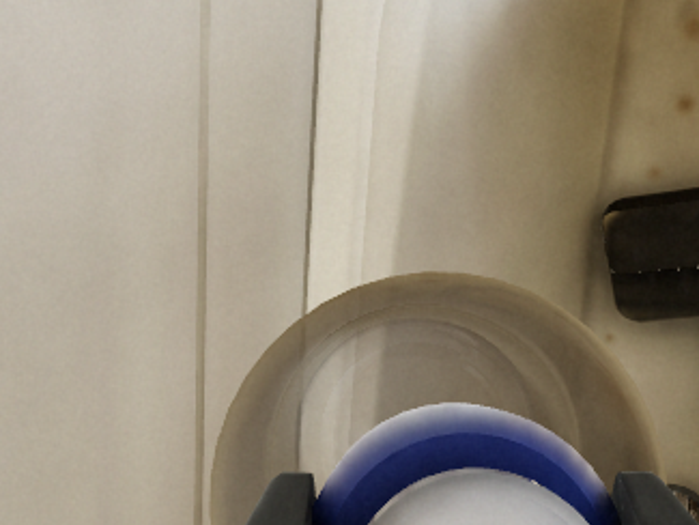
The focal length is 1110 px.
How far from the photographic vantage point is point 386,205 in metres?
0.34

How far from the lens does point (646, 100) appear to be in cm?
56.3

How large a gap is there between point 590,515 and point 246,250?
0.739 feet

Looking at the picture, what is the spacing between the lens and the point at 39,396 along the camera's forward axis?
0.773ft

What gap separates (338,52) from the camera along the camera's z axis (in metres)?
0.32

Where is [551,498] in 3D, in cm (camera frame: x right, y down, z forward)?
(1.3, 1.5, 7.1)

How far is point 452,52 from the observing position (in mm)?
359

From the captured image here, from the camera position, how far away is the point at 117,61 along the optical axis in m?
0.24

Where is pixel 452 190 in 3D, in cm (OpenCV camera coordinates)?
(3.6, -2.5, 38.4)

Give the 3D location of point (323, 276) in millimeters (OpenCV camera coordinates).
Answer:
(-8, 4, 338)

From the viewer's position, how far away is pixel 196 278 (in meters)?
0.28

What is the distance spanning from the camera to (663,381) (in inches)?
23.31

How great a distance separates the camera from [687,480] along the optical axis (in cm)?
59.9
